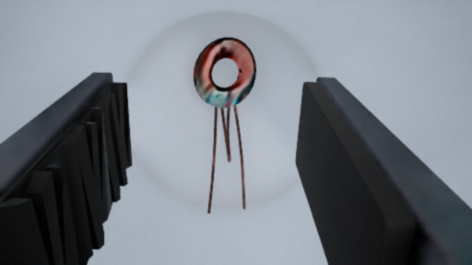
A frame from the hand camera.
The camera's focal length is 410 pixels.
**Question:** To get my fingers lined up with the spot at (x=133, y=186), which way and how far do I move sideways? Reply in plain English.
**Answer:** Measured sideways from the fingers, the position of the spot at (x=133, y=186) is 39 millimeters left.

**Question:** Is the spot at (x=133, y=186) beyond where the jaws end up after a 160 millimeters advance along their pointing direction?
**Answer:** No

**Question:** alignment move for the spot at (x=440, y=99)? Reply in plain English.
**Answer:** Along its own axes, the gripper should go toward the spot at (x=440, y=99) by 54 millimeters right and 1 millimeter up.

**Question:** find the forward offset of the coil at (x=221, y=48) from the fingertips along the approach axis
Reply in plain English.
**Answer:** The along-axis distance from the fingertips to the coil at (x=221, y=48) works out to 94 millimeters.

**Question:** fingertips to the spot at (x=296, y=12) under 30 millimeters?
**Answer:** No

**Question:** Along the gripper's pointing direction, how far is the fingertip plane from the spot at (x=440, y=99)? Reply in plain English.
**Answer:** The axial distance from the jaws to the spot at (x=440, y=99) is 11 millimeters.

